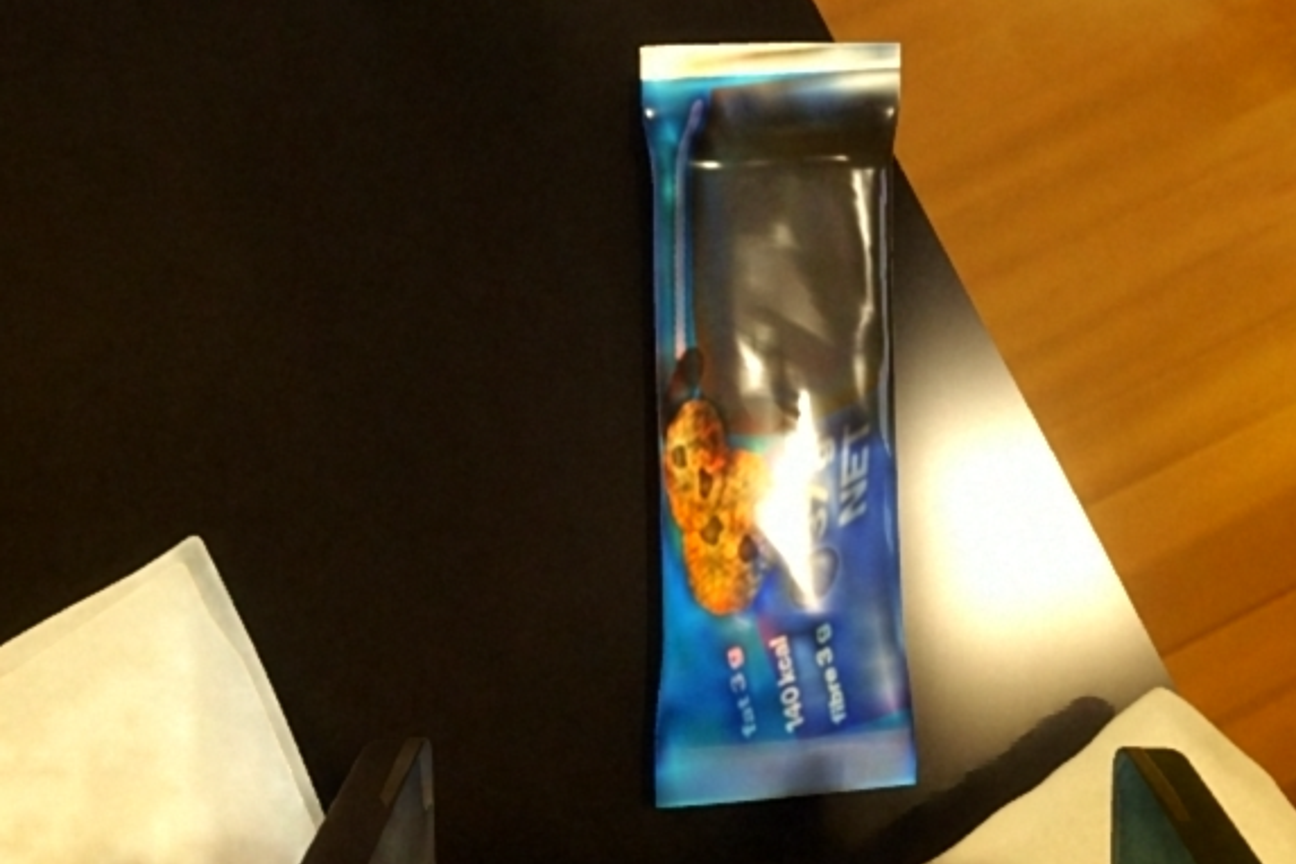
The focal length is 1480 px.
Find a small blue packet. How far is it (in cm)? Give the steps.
Location: (795, 659)
Opposite edges: (770, 43), (786, 795)
Span in the image = sqrt((786 - 770)^2 + (795 - 43)^2) = 752 px
Actual span ≈ 13.7 cm
Depth = focal length * actual span / span in the image = 1480 * 13.7 / 752 = 27.0 cm
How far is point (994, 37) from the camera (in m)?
1.097
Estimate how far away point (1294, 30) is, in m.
1.099
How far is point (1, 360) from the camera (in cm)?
28.2
